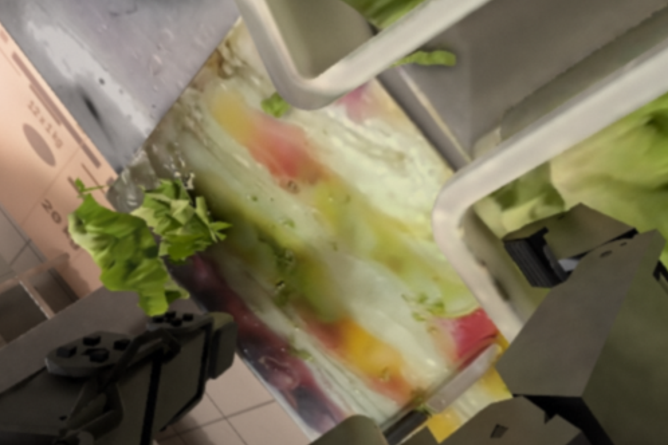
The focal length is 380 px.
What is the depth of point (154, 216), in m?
0.348
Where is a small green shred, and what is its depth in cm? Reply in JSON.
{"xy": [419, 59], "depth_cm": 24.7}
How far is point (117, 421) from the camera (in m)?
0.081
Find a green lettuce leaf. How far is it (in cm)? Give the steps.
Position in the image: (102, 228)
Opposite edges: (83, 194), (189, 263)
Apparent size = √((189 − 83)² + (263 − 194)²) = 126 px
True size ≈ 9.4 cm
Distance from the camera = focal length × true size / apparent size = 380 × 9.4 / 126 = 28.3 cm
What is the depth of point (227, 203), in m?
0.343
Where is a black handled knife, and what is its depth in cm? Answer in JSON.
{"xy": [433, 405], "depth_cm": 32.5}
